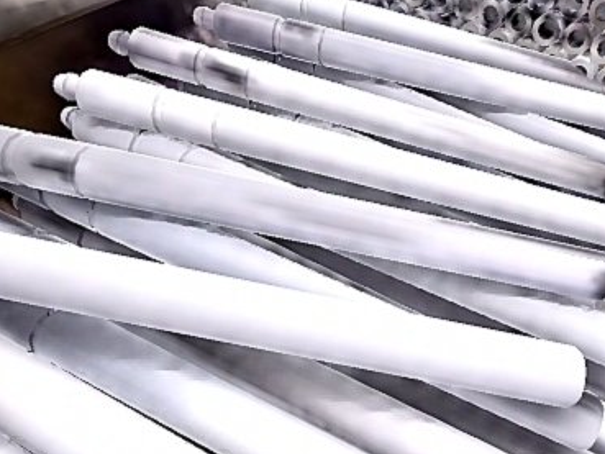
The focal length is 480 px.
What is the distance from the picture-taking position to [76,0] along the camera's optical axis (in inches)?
6.54

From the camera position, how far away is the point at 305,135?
120 mm

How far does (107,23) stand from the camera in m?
0.167

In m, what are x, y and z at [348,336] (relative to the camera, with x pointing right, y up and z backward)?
(0.008, -0.017, -0.074)

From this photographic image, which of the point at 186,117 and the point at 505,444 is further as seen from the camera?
the point at 186,117

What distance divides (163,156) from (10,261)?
46 millimetres

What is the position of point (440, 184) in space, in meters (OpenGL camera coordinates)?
(0.034, 0.010, -0.110)

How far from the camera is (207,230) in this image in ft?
0.351

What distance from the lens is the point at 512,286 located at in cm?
9.0

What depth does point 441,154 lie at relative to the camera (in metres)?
0.134

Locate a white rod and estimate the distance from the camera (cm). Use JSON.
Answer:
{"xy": [543, 269], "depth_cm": 8.3}

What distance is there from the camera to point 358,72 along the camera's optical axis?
159 mm

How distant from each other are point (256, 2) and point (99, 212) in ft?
0.338

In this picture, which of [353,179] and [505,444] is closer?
[505,444]

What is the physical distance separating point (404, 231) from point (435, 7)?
0.422ft

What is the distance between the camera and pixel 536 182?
129mm

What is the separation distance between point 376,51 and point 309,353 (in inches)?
4.22
